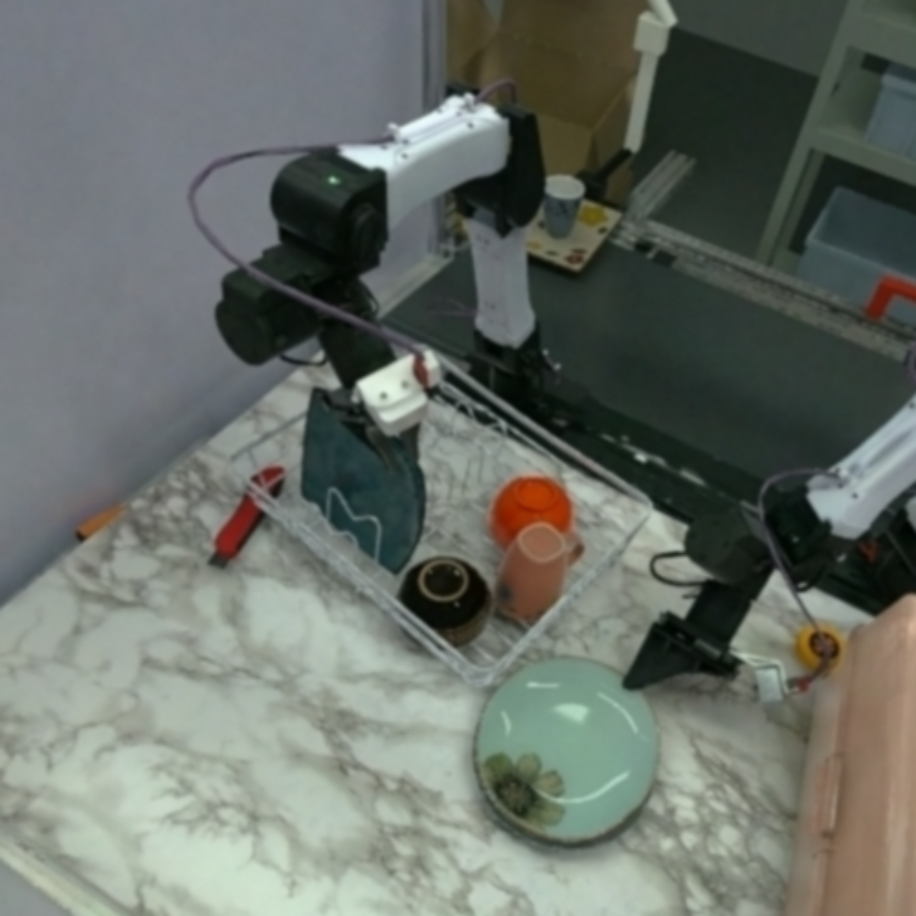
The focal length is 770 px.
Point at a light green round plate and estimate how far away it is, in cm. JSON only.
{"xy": [606, 744], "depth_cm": 83.5}
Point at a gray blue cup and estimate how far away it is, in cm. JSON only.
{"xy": [555, 219], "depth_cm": 137.6}
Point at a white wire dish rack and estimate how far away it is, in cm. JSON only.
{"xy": [637, 494], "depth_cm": 93.3}
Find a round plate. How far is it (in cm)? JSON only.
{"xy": [612, 834], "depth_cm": 77.8}
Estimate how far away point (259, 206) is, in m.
0.982
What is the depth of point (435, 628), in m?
0.842
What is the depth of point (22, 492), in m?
0.866
